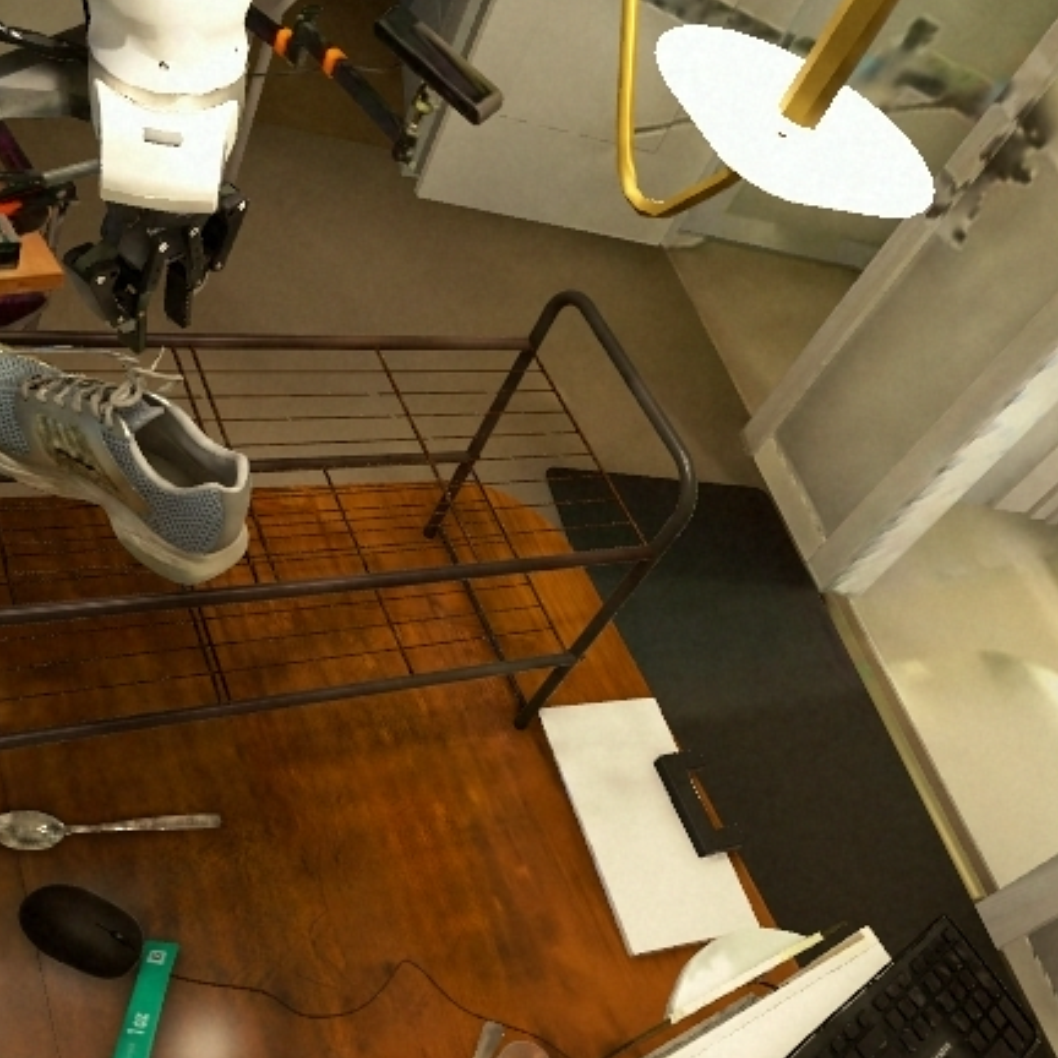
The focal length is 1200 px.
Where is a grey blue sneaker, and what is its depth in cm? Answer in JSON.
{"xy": [47, 446], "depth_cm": 88.3}
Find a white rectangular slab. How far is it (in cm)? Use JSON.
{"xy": [657, 860], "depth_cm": 131.0}
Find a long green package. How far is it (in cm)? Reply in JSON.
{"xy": [143, 1022], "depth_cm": 99.5}
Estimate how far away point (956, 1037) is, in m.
1.044
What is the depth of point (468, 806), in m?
1.276
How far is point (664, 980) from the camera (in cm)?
122.9
